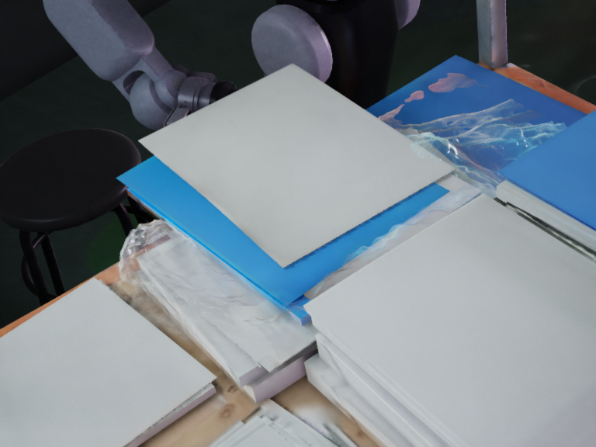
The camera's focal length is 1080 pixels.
The picture puts the point at column 163, row 371 at a depth of 3.9 feet.
The picture puts the point at column 266, row 261 at a depth of 4.0 feet.
The picture puts the blue sheet at column 160, row 188 at a depth of 4.5 feet.
The picture puts the white board at column 311, row 150 at a depth of 4.5 feet.
